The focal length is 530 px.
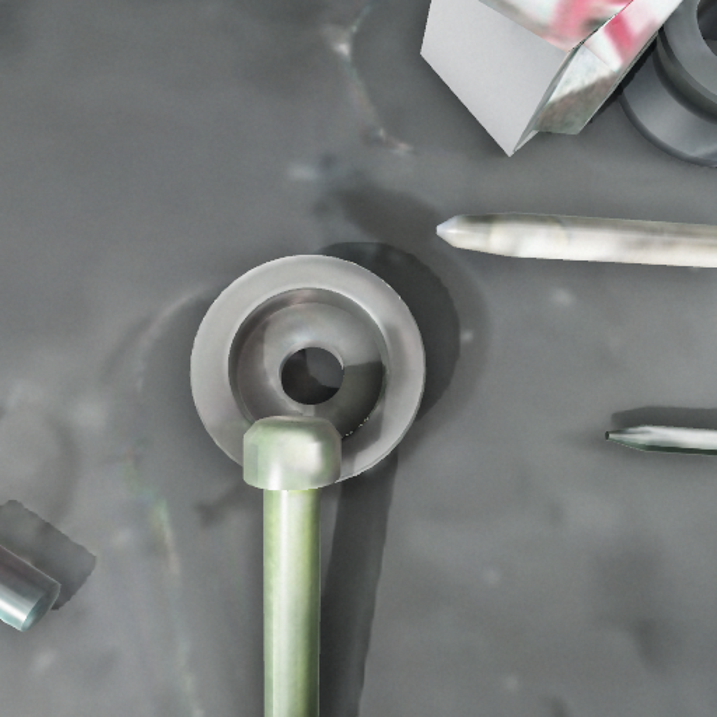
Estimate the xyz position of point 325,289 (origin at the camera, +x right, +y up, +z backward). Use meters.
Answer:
(-0.008, 0.016, -0.122)

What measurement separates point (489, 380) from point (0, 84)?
6.29 inches

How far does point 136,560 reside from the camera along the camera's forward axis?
126 mm

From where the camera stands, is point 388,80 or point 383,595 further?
point 388,80

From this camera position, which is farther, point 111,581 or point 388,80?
point 388,80

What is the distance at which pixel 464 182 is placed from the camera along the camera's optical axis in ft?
0.49

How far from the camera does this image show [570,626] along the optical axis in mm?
126

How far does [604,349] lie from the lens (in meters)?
0.14

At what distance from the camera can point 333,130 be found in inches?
5.94

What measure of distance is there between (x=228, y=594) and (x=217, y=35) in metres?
0.15

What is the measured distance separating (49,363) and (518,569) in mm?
128

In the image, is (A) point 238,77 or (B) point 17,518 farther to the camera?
(A) point 238,77

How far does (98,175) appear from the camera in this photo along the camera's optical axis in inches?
5.72

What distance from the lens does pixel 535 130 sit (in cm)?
15.3

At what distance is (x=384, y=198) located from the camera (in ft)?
0.48

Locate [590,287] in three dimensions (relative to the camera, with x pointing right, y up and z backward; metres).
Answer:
(0.063, 0.019, -0.144)

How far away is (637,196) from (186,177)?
0.13m
